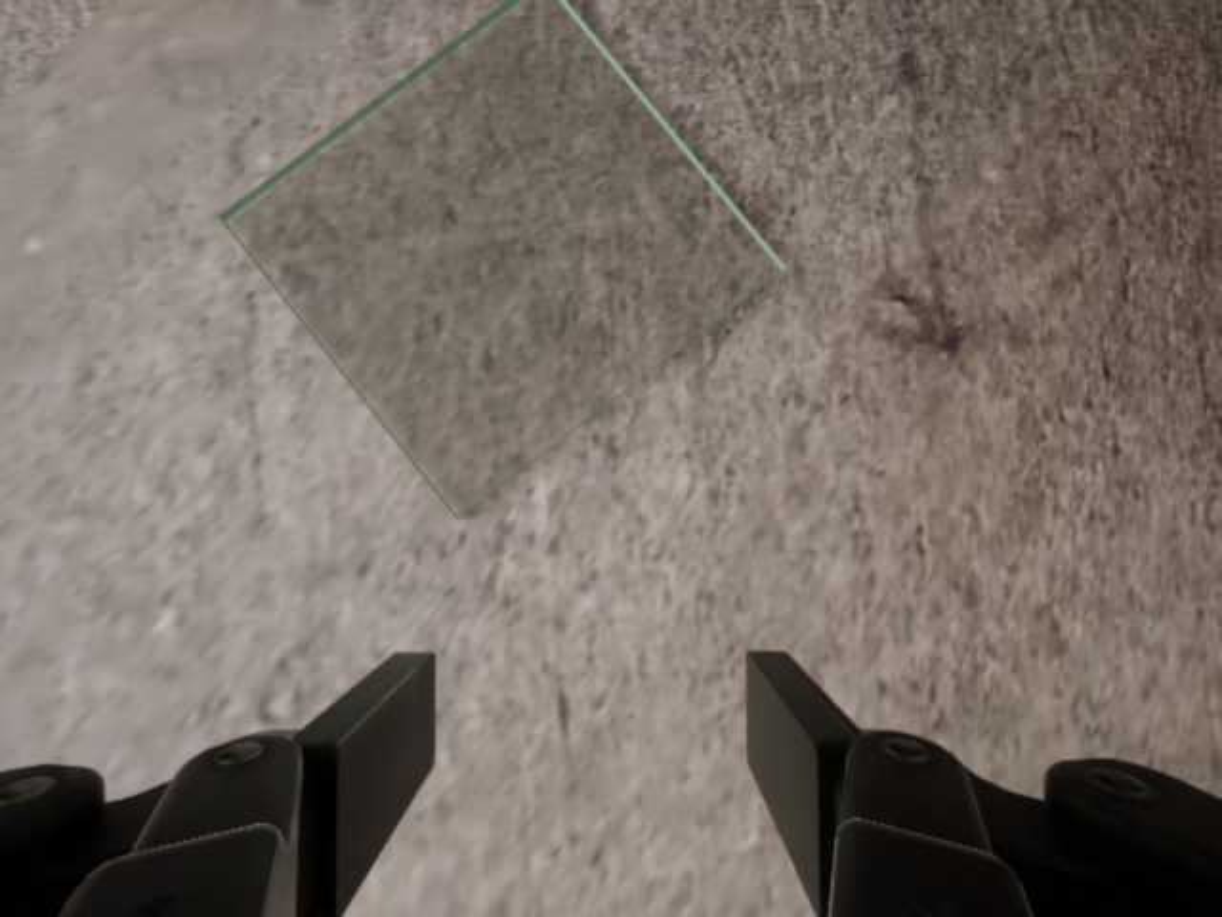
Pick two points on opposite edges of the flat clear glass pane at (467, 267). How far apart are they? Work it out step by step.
True size ≈ 15.8 cm
Edges: (336, 368), (664, 118)
Apparent size = √((664 - 336)² + (368 - 118)²) = 412 px
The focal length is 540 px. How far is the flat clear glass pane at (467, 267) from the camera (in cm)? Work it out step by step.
Depth = focal length · true size / apparent size = 540 · 15.8 / 412 = 20.7 cm
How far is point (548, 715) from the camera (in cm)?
20.9
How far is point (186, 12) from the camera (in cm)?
21.1
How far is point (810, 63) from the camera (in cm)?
21.4
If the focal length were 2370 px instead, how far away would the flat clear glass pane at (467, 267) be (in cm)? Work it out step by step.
Depth = focal length · true size / apparent size = 2370 · 15.8 / 412 = 90.9 cm
